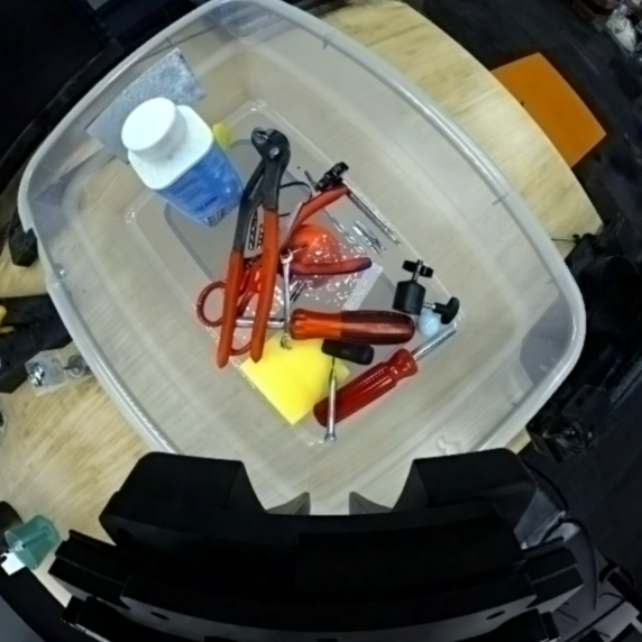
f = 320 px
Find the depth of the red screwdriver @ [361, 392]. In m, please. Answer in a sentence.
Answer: In camera coordinates, the red screwdriver @ [361, 392] has a depth of 0.276 meters.
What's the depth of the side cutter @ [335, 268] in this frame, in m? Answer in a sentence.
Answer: In camera coordinates, the side cutter @ [335, 268] has a depth of 0.274 meters.
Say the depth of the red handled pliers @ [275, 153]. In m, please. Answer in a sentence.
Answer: From the lens, the red handled pliers @ [275, 153] are about 0.274 meters away.
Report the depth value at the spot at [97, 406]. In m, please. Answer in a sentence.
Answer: The distance between the camera and the spot at [97, 406] comes out to 0.309 meters.
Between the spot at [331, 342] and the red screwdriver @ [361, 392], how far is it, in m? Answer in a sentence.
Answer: Measured point to point, the red screwdriver @ [361, 392] and the spot at [331, 342] are 0.053 meters apart.
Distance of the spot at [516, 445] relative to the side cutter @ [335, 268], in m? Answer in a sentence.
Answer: The straight-line distance between the side cutter @ [335, 268] and the spot at [516, 445] is 0.292 meters.
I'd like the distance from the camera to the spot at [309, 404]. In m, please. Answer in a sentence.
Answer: The camera sees the spot at [309, 404] at a depth of 0.292 meters.
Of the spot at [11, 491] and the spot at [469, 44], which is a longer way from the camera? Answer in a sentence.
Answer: For the spot at [11, 491] versus the spot at [469, 44], the deeper object is the spot at [469, 44].
